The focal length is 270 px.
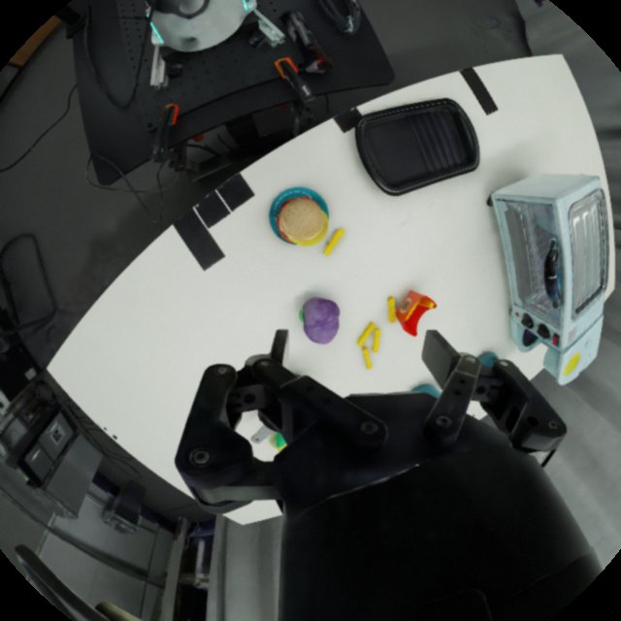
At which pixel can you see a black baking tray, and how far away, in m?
(395,143), 0.403 m

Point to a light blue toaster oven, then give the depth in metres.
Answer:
(538, 281), 0.396 metres

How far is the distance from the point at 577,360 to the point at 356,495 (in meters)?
0.698

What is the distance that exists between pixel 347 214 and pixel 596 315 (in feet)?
1.980

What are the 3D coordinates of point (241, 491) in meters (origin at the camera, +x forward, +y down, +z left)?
(0.066, 0.054, 0.021)

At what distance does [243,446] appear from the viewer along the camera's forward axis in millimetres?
71

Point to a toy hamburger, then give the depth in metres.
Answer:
(307, 214), 0.377 metres

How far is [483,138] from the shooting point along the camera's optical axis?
1.321ft

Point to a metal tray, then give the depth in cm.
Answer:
(579, 227), 28.4 cm

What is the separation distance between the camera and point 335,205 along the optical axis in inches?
17.42

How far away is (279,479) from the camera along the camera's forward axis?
0.214 ft

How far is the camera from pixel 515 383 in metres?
0.094

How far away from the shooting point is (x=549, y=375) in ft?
2.555

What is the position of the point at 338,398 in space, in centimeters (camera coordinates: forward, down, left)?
(8.7, 2.9, -0.9)

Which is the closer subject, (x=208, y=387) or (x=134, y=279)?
(x=208, y=387)

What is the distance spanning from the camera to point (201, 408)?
8.5cm

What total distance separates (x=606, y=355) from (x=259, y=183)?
1.351m

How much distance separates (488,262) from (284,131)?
934 millimetres

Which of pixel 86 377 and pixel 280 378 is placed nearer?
pixel 280 378

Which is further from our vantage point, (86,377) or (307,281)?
(86,377)

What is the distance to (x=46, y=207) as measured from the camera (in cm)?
95.6

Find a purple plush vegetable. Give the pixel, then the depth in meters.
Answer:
[321,325], 0.454 meters
